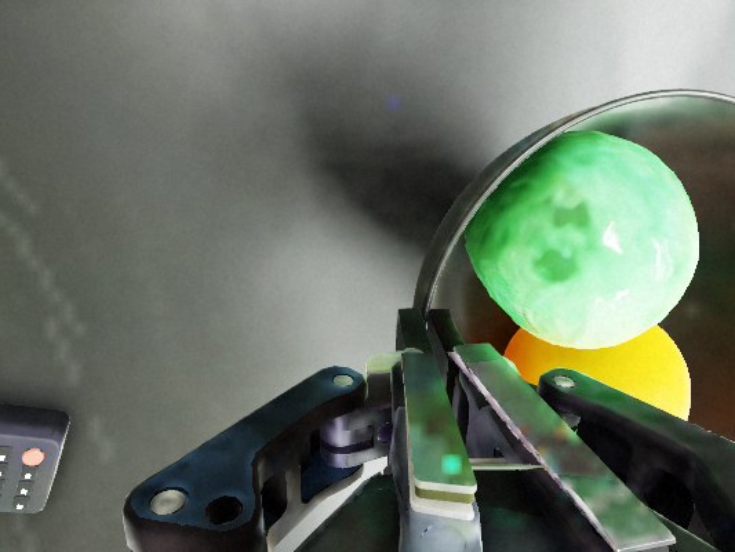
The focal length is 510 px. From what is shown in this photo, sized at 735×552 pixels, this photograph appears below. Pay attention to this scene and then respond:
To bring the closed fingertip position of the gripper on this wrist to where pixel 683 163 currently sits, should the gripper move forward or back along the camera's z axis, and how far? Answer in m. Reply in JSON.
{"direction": "forward", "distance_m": 0.040}

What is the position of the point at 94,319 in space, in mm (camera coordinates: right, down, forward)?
(-137, 22, 258)

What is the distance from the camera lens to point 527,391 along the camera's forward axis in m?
0.106

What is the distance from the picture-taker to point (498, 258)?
0.173m

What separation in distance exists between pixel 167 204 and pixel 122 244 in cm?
3.0

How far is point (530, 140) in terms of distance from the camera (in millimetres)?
166

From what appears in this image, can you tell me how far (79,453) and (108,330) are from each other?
77mm

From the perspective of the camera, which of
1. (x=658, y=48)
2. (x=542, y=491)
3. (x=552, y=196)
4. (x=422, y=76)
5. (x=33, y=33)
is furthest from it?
(x=658, y=48)

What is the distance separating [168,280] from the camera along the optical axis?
259mm

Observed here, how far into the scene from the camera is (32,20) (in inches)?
8.24

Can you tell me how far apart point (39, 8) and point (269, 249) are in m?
0.137

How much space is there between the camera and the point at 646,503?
112 mm

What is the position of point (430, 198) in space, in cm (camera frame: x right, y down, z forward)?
(3.4, -4.2, 27.5)

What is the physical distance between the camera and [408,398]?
0.328 feet

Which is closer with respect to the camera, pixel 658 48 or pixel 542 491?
pixel 542 491

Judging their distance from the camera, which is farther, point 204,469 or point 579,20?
point 579,20

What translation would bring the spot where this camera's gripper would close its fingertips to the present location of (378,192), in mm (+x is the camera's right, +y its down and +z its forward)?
(-13, -64, 92)

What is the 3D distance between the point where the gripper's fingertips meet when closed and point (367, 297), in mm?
114

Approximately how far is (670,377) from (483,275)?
3.27 inches

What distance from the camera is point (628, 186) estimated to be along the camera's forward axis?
158 millimetres

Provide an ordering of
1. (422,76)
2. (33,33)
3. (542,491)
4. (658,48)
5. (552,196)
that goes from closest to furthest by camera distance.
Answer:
(542,491)
(552,196)
(33,33)
(422,76)
(658,48)

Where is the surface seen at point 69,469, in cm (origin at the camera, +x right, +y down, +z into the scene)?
(-16.4, 10.7, 28.4)

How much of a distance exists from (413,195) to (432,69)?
62mm

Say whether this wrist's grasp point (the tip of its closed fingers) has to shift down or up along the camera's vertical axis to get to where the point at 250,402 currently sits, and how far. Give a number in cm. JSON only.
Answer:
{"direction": "down", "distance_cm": 5.1}

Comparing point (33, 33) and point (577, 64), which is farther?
point (577, 64)

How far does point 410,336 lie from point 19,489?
23.5 centimetres

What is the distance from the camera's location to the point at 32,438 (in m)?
0.255
